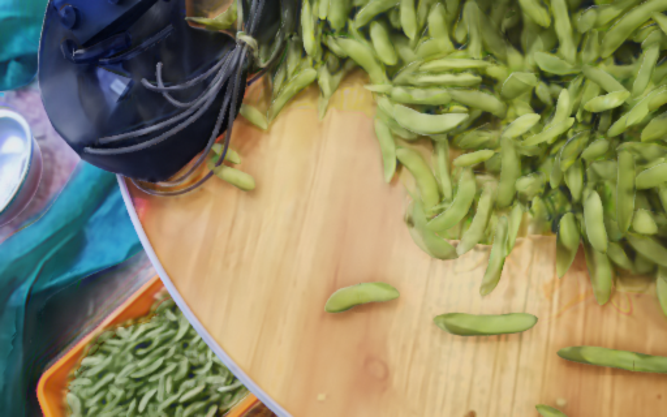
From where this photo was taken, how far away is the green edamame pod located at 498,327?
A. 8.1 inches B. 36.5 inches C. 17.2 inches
C
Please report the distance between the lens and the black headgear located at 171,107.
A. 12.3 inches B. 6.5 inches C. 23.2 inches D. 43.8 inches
C
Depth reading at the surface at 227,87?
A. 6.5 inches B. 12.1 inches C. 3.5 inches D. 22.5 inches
D
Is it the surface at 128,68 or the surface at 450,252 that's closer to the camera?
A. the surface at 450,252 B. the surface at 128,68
A
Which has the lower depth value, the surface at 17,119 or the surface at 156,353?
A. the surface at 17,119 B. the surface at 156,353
B
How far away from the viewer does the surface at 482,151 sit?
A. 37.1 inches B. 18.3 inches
B
